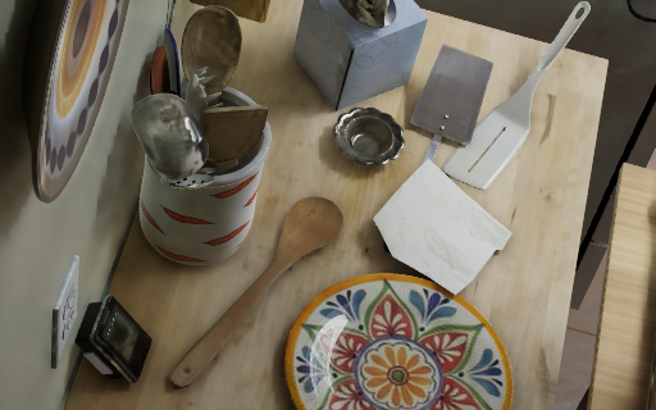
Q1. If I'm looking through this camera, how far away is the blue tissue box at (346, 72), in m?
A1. 2.03 m

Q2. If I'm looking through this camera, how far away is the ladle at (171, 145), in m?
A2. 1.63 m

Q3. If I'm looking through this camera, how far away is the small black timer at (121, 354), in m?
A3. 1.78 m

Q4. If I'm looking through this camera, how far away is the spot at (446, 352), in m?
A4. 1.89 m

